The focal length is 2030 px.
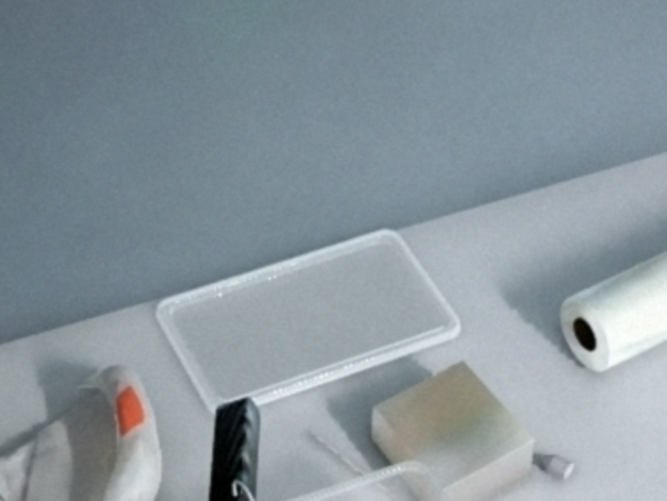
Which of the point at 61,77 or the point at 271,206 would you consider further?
the point at 271,206

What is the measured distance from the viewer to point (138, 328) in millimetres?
2531

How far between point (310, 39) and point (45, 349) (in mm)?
511

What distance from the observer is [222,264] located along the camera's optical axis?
257.3 centimetres

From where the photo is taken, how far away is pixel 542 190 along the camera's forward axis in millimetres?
2731

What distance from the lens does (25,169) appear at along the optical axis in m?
2.33

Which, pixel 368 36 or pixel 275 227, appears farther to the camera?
pixel 275 227

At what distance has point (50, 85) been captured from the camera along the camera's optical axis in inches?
88.80

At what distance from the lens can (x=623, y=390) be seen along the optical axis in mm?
2483

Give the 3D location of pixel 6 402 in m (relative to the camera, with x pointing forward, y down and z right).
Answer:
(2.439, 0.182, -0.393)

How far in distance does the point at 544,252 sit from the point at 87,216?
614 mm

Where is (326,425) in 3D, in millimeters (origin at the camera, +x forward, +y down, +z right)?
(2429, 209, -8)

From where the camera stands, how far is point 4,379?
2.46m

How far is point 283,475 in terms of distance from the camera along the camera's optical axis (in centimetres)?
237.4

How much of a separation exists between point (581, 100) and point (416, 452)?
57.8 centimetres

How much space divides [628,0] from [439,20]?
0.27 metres

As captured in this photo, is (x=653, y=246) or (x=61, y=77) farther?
(x=653, y=246)
